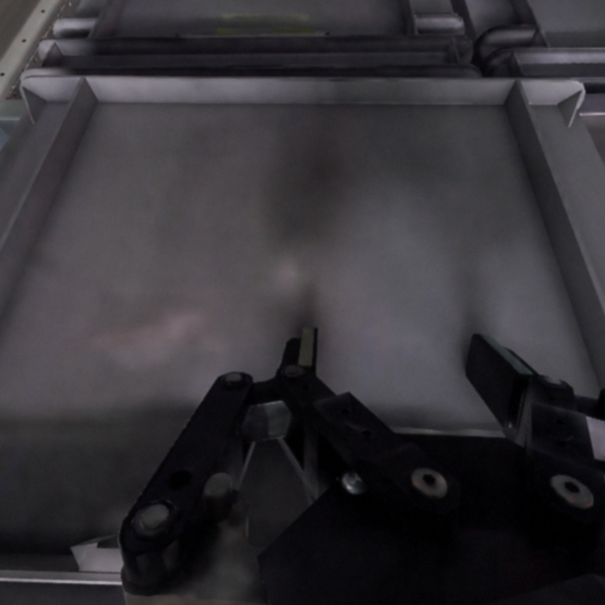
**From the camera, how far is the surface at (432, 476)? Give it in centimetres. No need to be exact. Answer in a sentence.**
The distance between the lens and the surface at (432, 476) is 6 cm.

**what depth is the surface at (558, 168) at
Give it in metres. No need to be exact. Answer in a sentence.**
From where the picture was taken, the surface at (558, 168) is about 0.21 m away.

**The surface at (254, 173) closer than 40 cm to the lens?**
Yes

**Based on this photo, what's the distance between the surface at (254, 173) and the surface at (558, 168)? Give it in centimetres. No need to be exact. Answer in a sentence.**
The surface at (558, 168) lies at a distance from the surface at (254, 173) of about 19 cm.

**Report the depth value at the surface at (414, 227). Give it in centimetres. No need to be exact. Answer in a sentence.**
The surface at (414, 227) sits 19 cm from the camera.

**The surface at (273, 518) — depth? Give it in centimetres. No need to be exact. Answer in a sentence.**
The estimated depth of the surface at (273, 518) from the camera is 14 cm.

